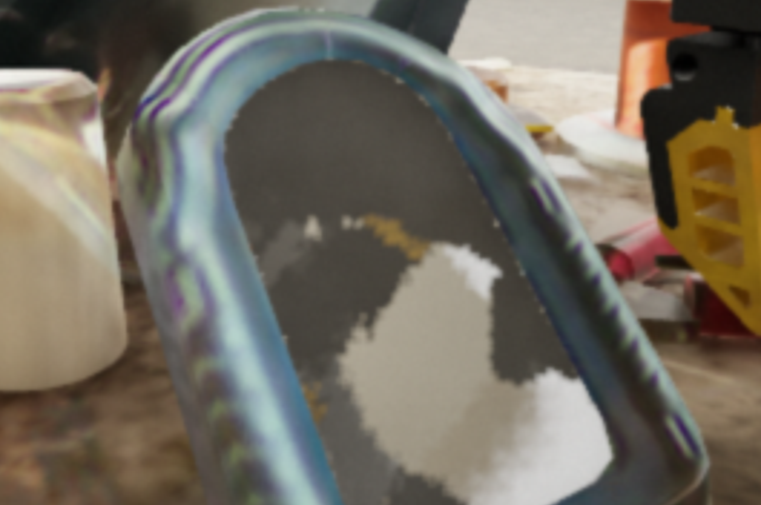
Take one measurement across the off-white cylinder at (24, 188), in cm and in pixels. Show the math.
Physical size ≈ 7.8 cm
Edges: (15, 68), (41, 389)
Apparent size = √((41 - 15)² + (389 - 68)²) = 322 px
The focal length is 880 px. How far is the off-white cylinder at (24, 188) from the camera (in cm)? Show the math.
Depth = focal length · physical size / apparent size = 880 · 7.8 / 322 = 21.3 cm
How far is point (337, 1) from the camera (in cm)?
27.3
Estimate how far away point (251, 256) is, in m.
0.142
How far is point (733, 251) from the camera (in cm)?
21.5
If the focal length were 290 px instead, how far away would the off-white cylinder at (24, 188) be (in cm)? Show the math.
Depth = focal length · physical size / apparent size = 290 · 7.8 / 322 = 7.0 cm
